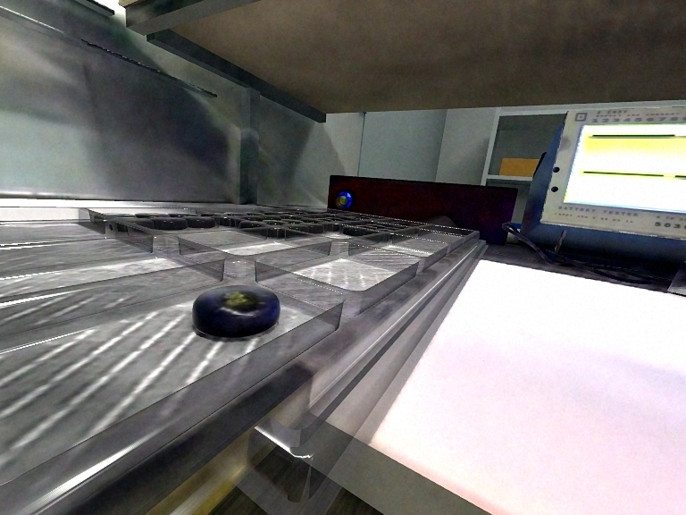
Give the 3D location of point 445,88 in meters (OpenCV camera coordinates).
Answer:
(0.267, -0.442, 0.727)

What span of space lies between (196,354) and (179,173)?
747mm

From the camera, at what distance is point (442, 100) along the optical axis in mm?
818

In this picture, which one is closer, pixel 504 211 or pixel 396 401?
pixel 396 401

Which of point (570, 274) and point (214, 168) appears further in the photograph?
point (214, 168)

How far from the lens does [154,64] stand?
1.972ft

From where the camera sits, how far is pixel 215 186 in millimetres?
788

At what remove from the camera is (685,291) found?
0.27m

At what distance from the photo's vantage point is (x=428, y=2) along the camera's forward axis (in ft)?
1.38

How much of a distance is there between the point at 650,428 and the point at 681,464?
0.045 ft

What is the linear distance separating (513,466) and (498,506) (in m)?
0.01

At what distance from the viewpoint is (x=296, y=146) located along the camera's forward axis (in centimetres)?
105.2

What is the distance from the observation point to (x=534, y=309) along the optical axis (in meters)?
0.19

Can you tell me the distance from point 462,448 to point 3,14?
75.5 centimetres

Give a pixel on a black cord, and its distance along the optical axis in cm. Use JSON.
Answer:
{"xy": [515, 232], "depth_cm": 36.4}

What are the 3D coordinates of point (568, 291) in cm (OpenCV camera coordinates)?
(19.5, 3.0, 24.1)

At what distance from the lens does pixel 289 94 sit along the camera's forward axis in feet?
3.00

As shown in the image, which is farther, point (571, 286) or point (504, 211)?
point (504, 211)
